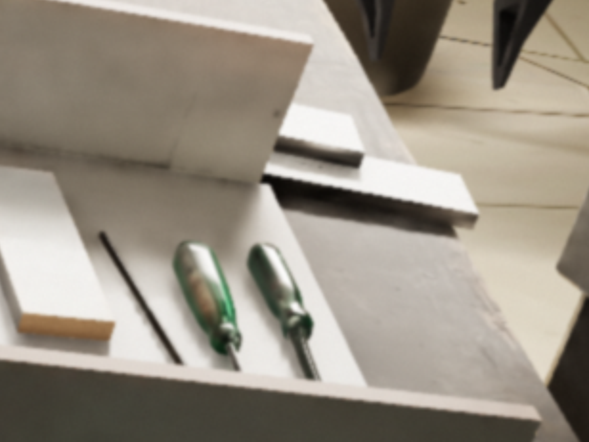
> How far does the long green screwdriver at <280, 284> lie from the point of view of this shot, in m?
1.50 m
> Check whether point <117, 289> lies at a greater depth than point <69, 439>. Reply YES or NO.
YES
> From where this photo was taken, how far away is point <184, 123>, in m?
1.63 m
> How far is point <442, 398> from where the picture was taken, in m?
1.22 m
> How far does point <111, 106> lie from the point of view of this shot, in m?
1.61 m
> From the camera, how far is point <316, 175>, in m?
1.71 m
> Is point <43, 318> in excess of 2.3 m from the lens? Reply YES or NO.
NO
> Any idea how far point <43, 318> is from the long green screwdriver at <280, 284>, in m?
0.19 m
